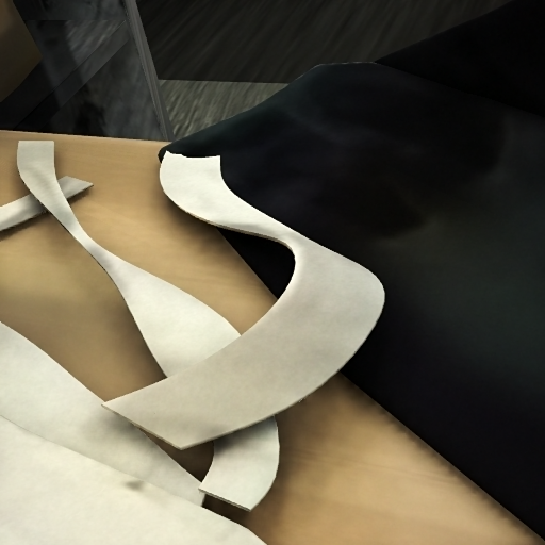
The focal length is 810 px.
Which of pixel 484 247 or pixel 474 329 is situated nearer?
pixel 474 329

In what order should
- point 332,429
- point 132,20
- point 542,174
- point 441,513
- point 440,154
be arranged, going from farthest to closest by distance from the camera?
1. point 132,20
2. point 440,154
3. point 542,174
4. point 332,429
5. point 441,513

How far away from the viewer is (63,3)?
1182 mm

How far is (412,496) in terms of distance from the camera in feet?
0.816

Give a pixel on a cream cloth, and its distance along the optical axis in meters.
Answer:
(216, 394), 0.253 meters

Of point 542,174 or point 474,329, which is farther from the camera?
point 542,174

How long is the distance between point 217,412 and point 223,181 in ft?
0.483

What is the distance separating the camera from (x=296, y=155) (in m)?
0.379

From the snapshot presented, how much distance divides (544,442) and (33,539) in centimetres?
15.1

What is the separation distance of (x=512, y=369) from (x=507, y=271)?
0.045 meters

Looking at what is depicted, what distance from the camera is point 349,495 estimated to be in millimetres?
252

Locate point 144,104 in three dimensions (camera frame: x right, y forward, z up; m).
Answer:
(-0.199, 1.257, 0.260)

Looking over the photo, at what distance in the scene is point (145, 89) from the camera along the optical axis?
4.056 feet

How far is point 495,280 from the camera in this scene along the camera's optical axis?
0.969ft

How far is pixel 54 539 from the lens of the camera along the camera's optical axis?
22.1cm

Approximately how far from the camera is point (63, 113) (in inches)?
52.43

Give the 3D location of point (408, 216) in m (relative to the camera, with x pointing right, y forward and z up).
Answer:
(0.056, 0.333, 0.023)

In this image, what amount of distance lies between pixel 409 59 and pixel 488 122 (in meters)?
0.062
